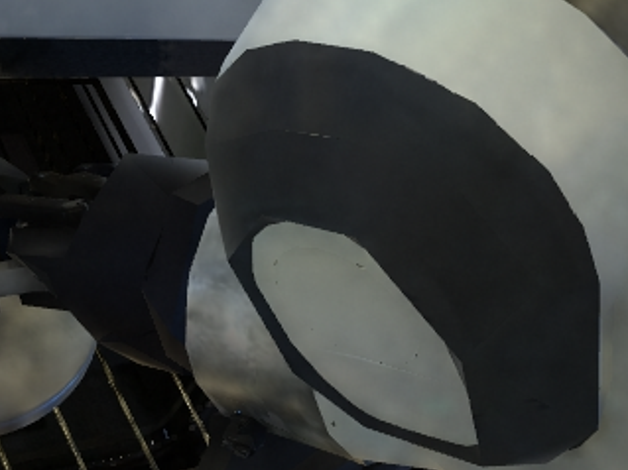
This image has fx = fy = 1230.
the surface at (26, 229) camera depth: 41.7 cm
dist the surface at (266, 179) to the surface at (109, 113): 74.3 cm
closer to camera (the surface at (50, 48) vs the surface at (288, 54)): the surface at (288, 54)
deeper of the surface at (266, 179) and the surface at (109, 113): the surface at (109, 113)
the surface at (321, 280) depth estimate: 23.6 cm
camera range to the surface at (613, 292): 22.6 cm
